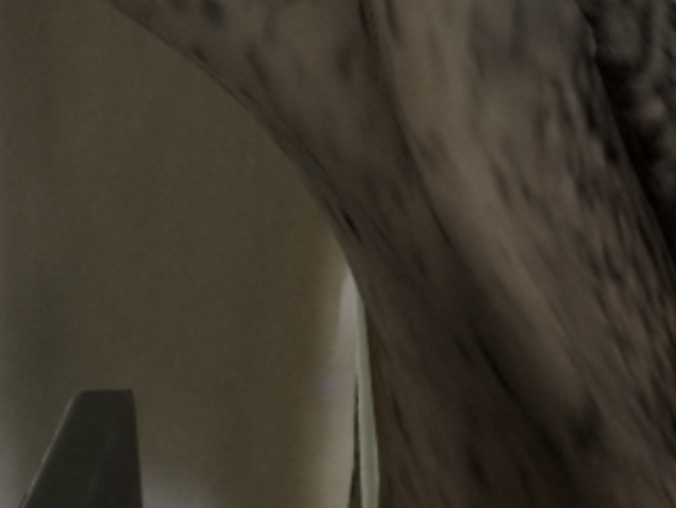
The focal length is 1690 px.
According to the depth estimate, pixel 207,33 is 15.6 centimeters from the camera.
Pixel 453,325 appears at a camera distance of 14.0 centimeters.
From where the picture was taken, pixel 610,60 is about 15.0 centimeters away.
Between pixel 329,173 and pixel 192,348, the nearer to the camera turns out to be pixel 329,173.
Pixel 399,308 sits 14.7 centimeters from the camera.
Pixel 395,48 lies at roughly 14.1 centimeters from the camera.
